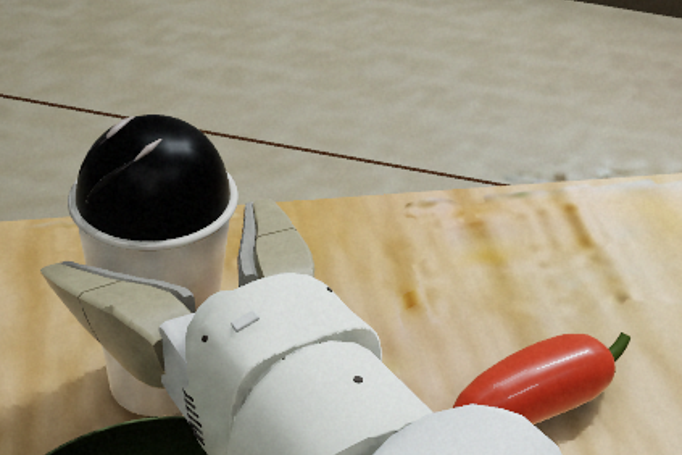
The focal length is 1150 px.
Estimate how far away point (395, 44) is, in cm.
209.2
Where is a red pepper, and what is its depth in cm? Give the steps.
Position in the image: (534, 392)
Opposite edges: (531, 345), (558, 414)
Span in the image = √((558 − 531)² + (414 − 345)²) = 74 px
Actual span ≈ 4.5 cm
Distance = focal length × actual span / span in the image = 1150 × 4.5 / 74 = 69.9 cm
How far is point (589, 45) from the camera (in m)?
2.148
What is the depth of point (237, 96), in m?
1.896
